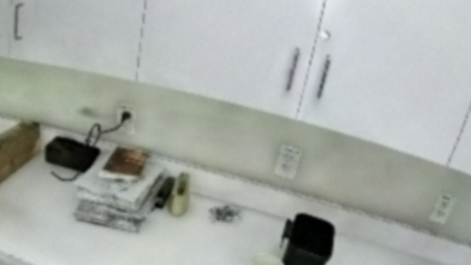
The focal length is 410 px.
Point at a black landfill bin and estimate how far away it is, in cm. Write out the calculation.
Position in the image: (299, 257)
Edge pixels: (285, 249), (326, 263)
Size in pixels = √((326 − 285)² + (263 − 249)²) = 43 px
Actual size ≈ 11.4 cm
Depth = focal length × actual size / size in pixels = 410 × 11.4 / 43 = 108.7 cm
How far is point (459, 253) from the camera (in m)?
1.294
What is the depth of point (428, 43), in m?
0.791
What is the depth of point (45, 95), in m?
1.531
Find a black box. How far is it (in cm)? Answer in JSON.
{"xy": [67, 152], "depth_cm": 148.3}
